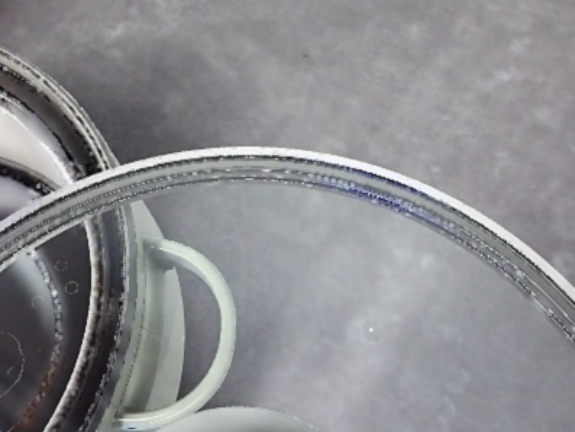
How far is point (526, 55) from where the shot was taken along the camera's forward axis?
17.35 inches

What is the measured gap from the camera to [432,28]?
447mm

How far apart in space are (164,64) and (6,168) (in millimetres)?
131

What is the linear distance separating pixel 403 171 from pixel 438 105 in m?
0.05

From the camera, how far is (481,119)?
1.384 feet

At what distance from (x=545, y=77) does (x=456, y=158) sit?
8.6 cm

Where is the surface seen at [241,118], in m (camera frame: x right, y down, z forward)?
(-0.029, -0.061, 0.418)

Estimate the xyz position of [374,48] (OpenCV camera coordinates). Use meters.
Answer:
(0.057, -0.109, 0.440)

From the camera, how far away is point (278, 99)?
424mm

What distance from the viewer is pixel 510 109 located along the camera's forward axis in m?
0.42

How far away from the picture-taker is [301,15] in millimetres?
449

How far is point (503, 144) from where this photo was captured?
1.363 feet

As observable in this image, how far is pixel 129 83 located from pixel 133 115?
2.4 centimetres

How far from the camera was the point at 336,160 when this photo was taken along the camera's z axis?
0.20 metres

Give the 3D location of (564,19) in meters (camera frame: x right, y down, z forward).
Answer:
(0.184, -0.131, 0.452)

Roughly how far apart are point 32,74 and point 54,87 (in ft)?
0.04

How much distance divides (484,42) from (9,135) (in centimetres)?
30.1

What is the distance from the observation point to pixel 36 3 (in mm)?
449
